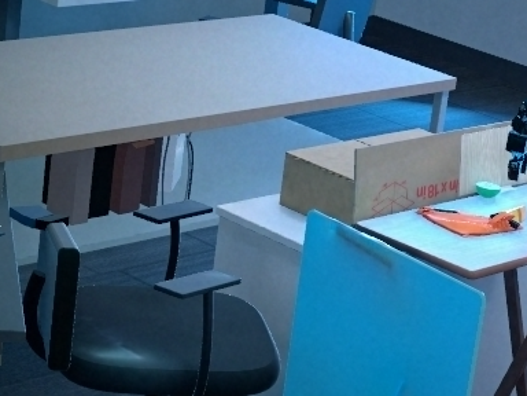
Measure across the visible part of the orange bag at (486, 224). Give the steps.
Actual span ≈ 21.9 cm
Edges: (431, 221), (523, 227)
Span in pixels = √((523 − 431)² + (227 − 221)²) = 92 px
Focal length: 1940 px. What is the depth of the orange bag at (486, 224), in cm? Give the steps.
Distance from the camera = focal length × actual span / span in pixels = 1940 × 21.9 / 92 = 461.8 cm
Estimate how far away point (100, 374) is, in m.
4.029
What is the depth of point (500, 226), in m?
4.388
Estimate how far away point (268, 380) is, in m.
4.136
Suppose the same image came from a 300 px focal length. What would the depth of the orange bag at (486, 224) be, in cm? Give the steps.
Distance from the camera = focal length × actual span / span in pixels = 300 × 21.9 / 92 = 71.4 cm
